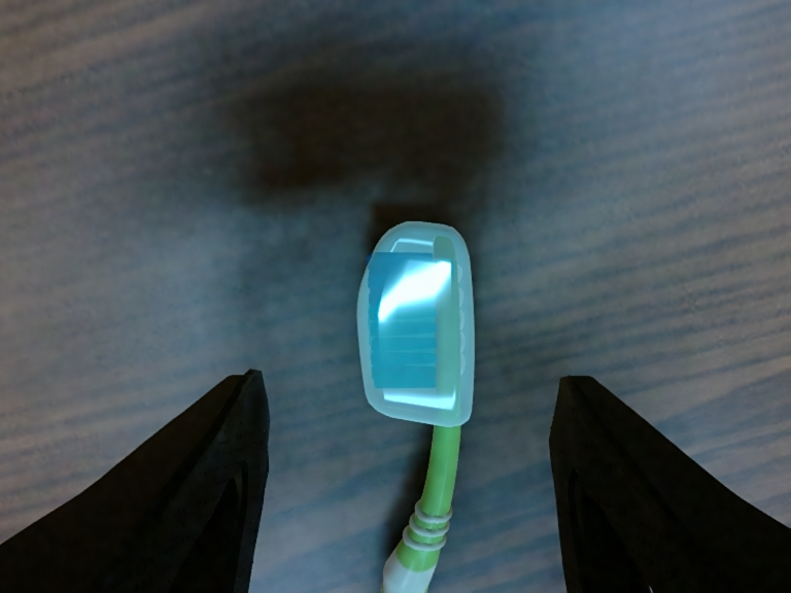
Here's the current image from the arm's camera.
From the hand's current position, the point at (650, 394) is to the right.
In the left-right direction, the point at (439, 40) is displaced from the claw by 0.005 m right.
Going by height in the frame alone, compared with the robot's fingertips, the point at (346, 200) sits higher.
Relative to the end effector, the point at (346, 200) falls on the left.
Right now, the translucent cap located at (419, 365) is 0.026 m from the gripper tips.
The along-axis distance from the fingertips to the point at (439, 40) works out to 0.060 m.
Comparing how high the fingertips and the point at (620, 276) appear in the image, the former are lower.
